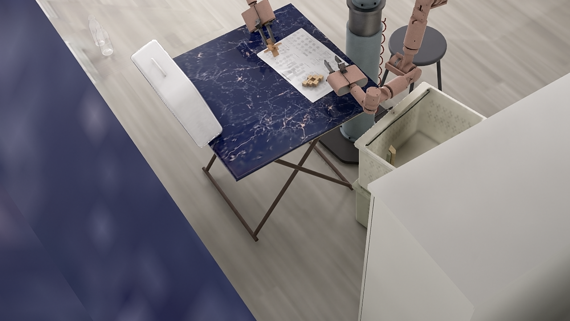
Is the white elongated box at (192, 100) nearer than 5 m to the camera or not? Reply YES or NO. YES
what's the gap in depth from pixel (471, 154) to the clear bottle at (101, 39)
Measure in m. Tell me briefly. Looks like 2.00 m.
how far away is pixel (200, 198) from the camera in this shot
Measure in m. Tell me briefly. It's roughly 3.58 m from the lens.
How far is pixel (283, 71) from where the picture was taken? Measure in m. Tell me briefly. That's 3.07 m.
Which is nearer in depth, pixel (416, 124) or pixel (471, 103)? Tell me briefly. Should be pixel (416, 124).
